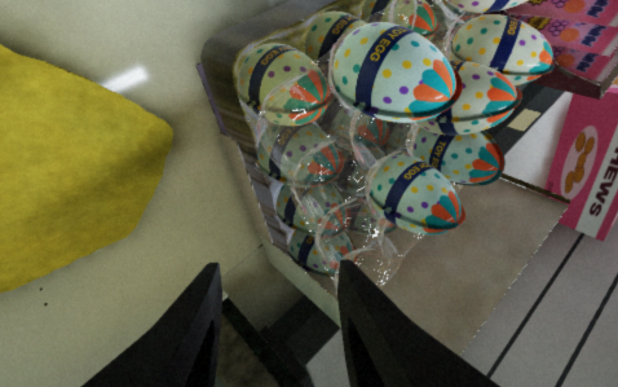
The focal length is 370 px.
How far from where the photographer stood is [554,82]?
32.2 centimetres

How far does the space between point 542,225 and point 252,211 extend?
0.262 m

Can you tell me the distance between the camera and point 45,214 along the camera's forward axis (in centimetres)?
18.8

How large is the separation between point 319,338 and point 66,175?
0.271 meters

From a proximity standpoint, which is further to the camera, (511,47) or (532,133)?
(532,133)

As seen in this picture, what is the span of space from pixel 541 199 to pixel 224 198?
0.302 m

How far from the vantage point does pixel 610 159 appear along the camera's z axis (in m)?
0.652

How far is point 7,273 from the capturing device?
0.189m

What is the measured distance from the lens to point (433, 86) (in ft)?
0.549

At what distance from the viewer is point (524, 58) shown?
0.806 feet

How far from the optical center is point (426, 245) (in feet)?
1.167

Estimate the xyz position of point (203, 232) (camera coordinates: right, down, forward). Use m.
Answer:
(-0.085, 0.029, 0.293)

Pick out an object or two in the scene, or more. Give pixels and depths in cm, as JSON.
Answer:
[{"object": "toy egg", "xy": [409, 189], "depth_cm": 24.0}]

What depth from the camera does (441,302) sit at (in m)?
0.316

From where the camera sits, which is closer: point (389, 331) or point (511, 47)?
point (389, 331)

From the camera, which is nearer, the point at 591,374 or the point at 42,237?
the point at 42,237

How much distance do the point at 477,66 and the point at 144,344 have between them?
0.757 ft

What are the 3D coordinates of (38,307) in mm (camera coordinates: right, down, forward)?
(-169, 69, 226)
